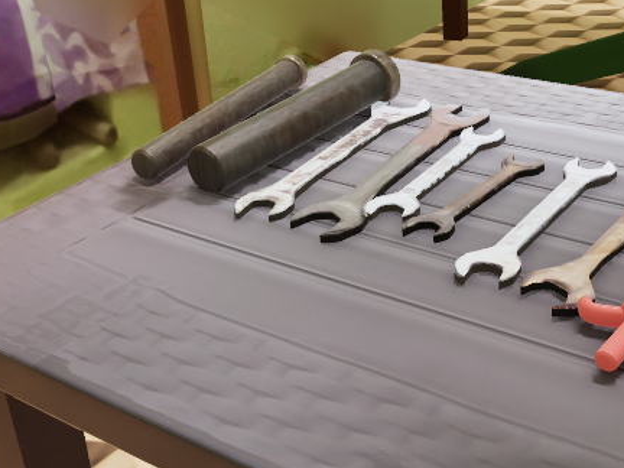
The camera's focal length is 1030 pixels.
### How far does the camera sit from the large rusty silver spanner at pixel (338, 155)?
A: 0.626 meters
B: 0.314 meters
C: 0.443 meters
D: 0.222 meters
A

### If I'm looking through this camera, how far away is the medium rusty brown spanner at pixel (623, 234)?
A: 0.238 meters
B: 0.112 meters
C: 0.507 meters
C

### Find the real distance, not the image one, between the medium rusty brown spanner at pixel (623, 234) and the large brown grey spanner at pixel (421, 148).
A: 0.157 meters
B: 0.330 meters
A

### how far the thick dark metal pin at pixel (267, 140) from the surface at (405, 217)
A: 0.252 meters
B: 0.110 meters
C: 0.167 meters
B

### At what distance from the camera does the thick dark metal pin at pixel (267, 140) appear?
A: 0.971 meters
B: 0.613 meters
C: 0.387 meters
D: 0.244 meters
B

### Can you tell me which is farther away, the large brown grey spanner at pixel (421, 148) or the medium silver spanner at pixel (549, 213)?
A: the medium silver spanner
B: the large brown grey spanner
B

